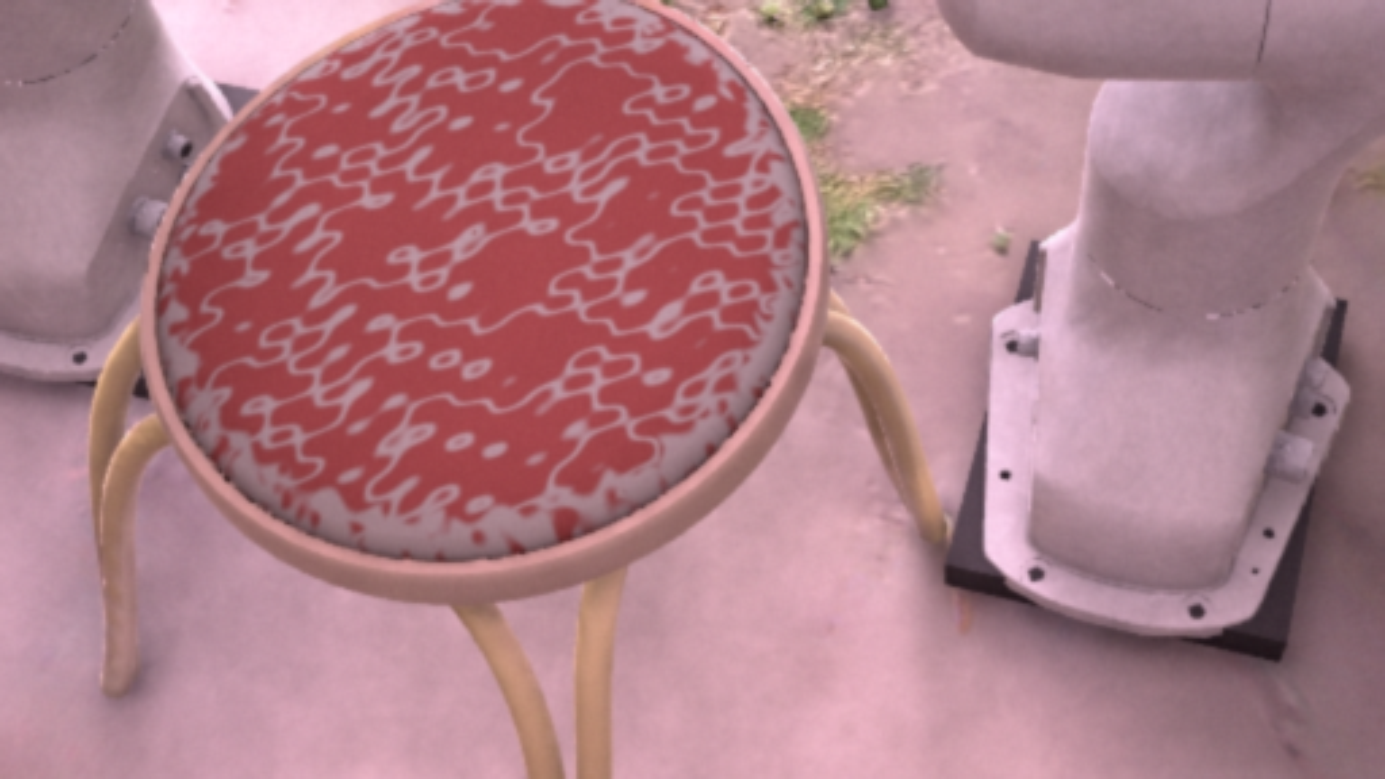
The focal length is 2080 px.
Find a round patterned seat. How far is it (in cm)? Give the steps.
Location: (426, 331)
Endpoints: (160, 279), (803, 279)
Apparent size = 803 − 160 = 643 px
Real size ≈ 27.4 cm
Depth = focal length × real size ÷ apparent size = 2080 × 27.4 ÷ 643 = 88.6 cm
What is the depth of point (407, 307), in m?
0.857
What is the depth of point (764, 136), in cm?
88.9
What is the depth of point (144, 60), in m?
1.134
